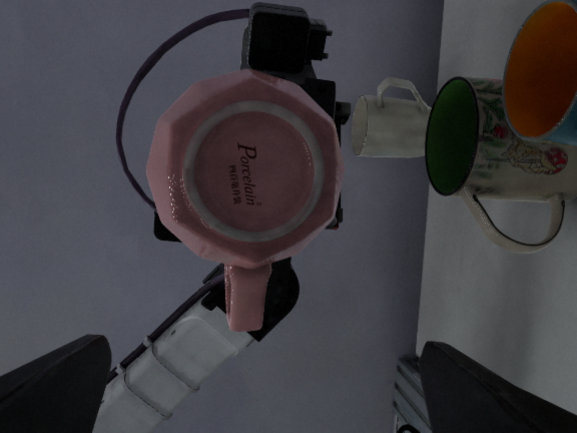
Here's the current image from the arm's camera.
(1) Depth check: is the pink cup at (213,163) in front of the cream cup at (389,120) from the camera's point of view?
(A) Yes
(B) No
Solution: A
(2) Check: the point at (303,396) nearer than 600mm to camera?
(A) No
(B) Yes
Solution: A
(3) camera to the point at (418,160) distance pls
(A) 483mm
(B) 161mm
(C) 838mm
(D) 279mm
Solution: C
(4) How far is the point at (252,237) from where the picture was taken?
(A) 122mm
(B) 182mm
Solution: B
